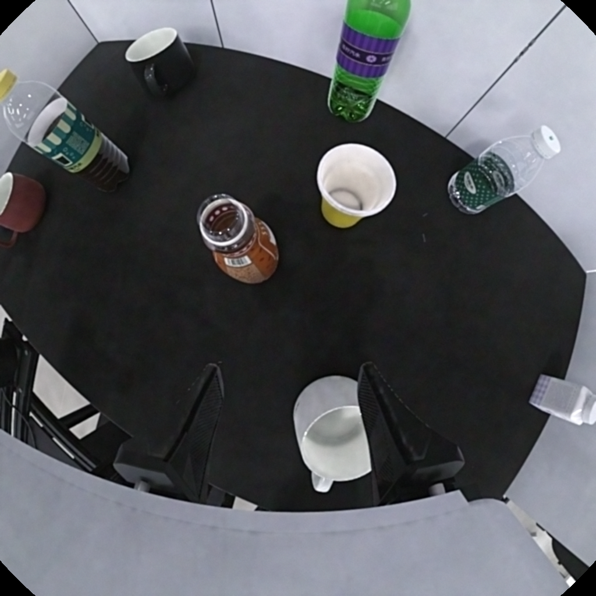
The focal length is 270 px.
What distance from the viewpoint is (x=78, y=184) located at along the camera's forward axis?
31.0 centimetres

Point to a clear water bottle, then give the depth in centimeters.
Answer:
(483,176), 23.8 centimeters

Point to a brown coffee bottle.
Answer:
(221, 223)

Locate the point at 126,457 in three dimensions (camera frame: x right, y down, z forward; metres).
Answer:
(-0.056, 0.052, 0.066)

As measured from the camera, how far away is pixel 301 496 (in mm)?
305

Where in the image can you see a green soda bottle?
(372, 48)

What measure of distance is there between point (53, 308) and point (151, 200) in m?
0.235

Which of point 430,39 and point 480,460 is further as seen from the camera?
point 480,460

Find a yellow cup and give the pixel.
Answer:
(348, 178)

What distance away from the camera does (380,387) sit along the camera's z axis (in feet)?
0.371

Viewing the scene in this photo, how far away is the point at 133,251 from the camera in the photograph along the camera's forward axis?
0.310m

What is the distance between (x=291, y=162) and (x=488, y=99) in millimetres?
274

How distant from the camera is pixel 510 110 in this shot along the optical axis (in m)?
0.209

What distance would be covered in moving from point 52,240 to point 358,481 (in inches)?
23.08

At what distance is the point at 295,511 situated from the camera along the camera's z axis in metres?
0.304

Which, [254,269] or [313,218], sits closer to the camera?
[254,269]

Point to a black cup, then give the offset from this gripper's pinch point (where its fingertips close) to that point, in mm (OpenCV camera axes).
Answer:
[170, 57], offset (-175, -379, 111)

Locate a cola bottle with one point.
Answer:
(98, 167)

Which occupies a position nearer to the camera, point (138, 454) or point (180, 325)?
point (138, 454)

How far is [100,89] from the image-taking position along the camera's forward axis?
12.43 inches

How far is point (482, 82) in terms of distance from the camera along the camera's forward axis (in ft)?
0.654

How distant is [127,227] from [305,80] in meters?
0.335

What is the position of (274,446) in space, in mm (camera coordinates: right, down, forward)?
(-29, 185, 307)
